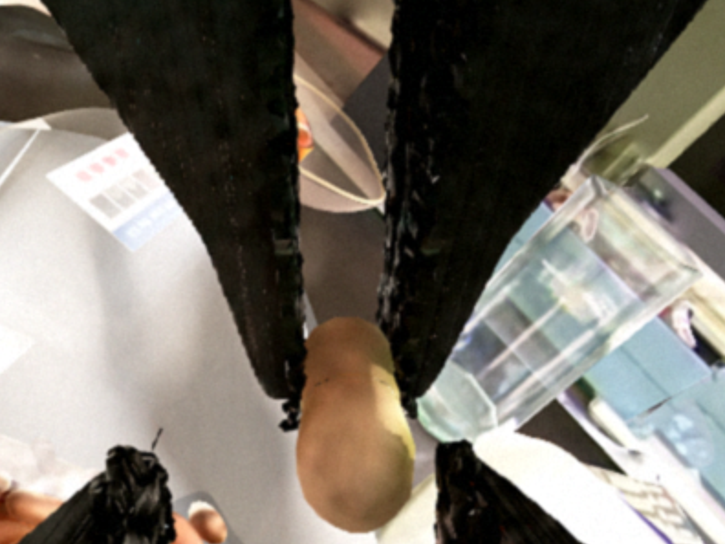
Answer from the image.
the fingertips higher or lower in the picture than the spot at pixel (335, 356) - lower
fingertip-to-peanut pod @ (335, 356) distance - 18 mm
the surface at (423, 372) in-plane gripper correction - 15 mm right, 6 mm up
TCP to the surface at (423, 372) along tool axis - 15 mm
